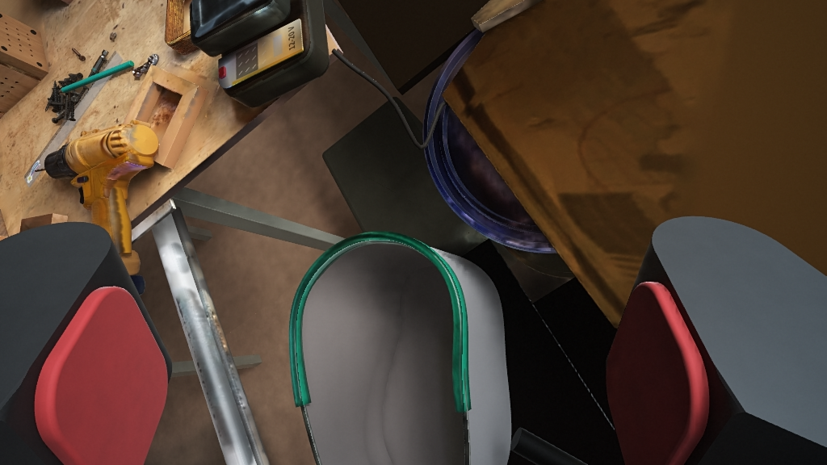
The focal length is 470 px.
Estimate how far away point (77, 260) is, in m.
0.087
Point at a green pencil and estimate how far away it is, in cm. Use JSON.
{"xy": [61, 90], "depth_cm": 66.0}
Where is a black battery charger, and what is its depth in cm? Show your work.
Location: (270, 73)
Edges: (230, 96), (325, 23)
Apparent size = √((325 − 230)² + (96 − 23)²) = 120 px
True size ≈ 12.7 cm
Depth = focal length × true size / apparent size = 470 × 12.7 / 120 = 49.7 cm
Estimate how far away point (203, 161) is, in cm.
54.4
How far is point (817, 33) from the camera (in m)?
0.422
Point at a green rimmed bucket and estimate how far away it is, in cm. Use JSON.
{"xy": [420, 351], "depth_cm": 74.5}
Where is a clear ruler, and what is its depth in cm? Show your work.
Location: (50, 148)
Edges: (26, 182), (101, 79)
Apparent size = √((101 − 26)² + (182 − 79)²) = 127 px
True size ≈ 18.8 cm
Depth = focal length × true size / apparent size = 470 × 18.8 / 127 = 69.6 cm
